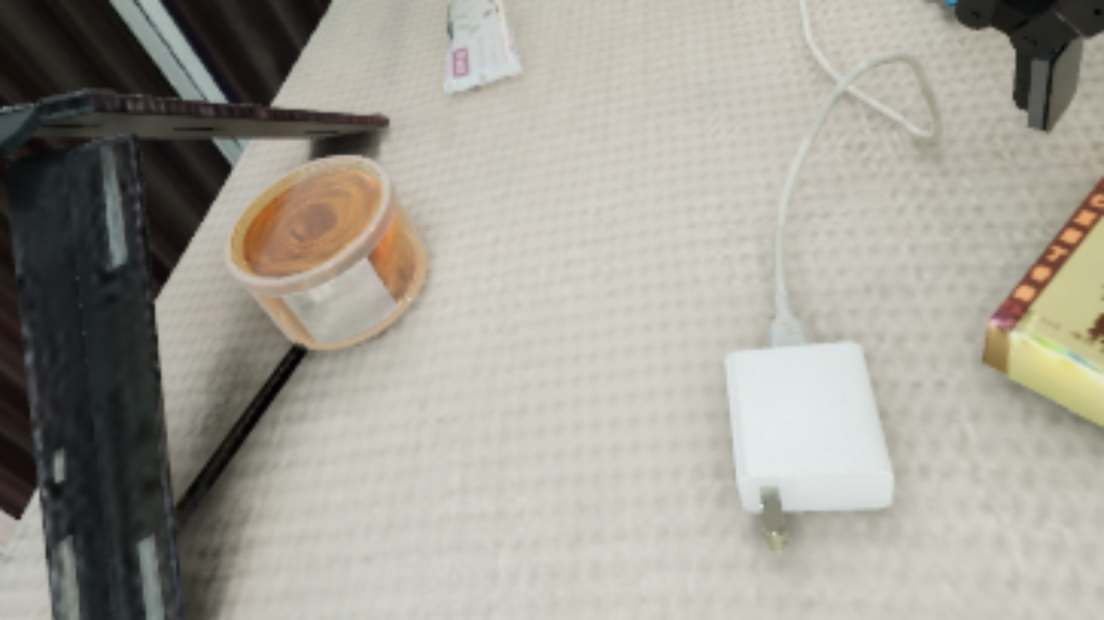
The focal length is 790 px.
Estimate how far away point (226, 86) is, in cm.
108.1
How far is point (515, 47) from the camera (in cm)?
54.2
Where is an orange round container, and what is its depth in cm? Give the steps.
Pixel: (369, 284)
Edges: (282, 332), (425, 245)
Size in the image = sqrt((425 - 282)^2 + (332 - 245)^2) = 167 px
True size: about 8.3 cm
Depth = focal length * true size / size in the image = 790 * 8.3 / 167 = 39.3 cm
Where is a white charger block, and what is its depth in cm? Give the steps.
Pixel: (795, 405)
Edges: (782, 346), (823, 510)
Size in the image = sqrt((823 - 782)^2 + (510 - 346)^2) = 169 px
True size: about 5.7 cm
Depth = focal length * true size / size in the image = 790 * 5.7 / 169 = 26.6 cm
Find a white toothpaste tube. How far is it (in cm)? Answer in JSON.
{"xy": [485, 41], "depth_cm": 54.8}
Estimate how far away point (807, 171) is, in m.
0.391
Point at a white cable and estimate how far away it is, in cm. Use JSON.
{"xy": [780, 220], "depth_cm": 32.5}
